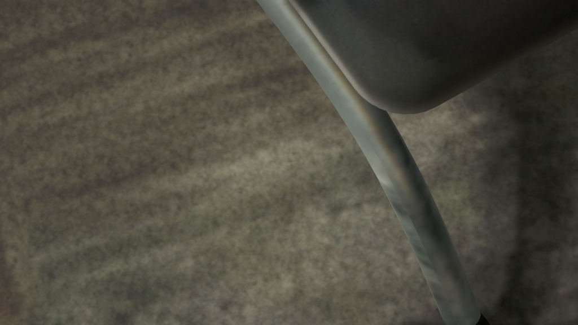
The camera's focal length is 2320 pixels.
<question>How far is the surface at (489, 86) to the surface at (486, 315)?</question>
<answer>0.15 m</answer>
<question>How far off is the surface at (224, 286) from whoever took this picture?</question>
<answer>1.43 m</answer>
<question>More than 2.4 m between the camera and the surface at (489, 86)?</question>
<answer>no</answer>
